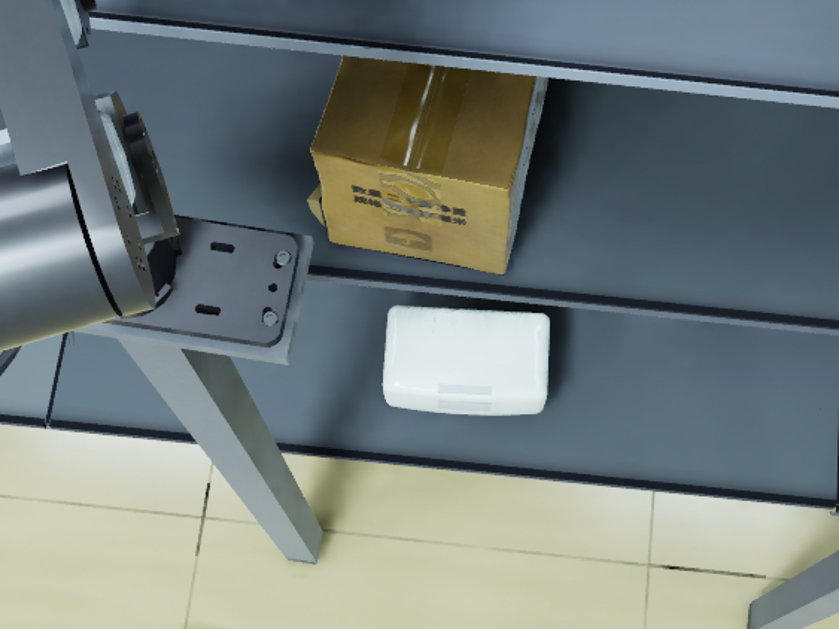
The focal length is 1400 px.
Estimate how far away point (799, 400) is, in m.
1.821
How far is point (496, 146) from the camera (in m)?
1.157
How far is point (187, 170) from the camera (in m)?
1.367
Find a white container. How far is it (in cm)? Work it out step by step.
Position in the image: (495, 371)
Edge pixels: (384, 357), (548, 366)
Span in the image = √((548 − 384)² + (366 − 357)²) = 164 px
True span ≈ 19.5 cm
Depth = focal length × true span ÷ span in the image = 1400 × 19.5 ÷ 164 = 166.5 cm
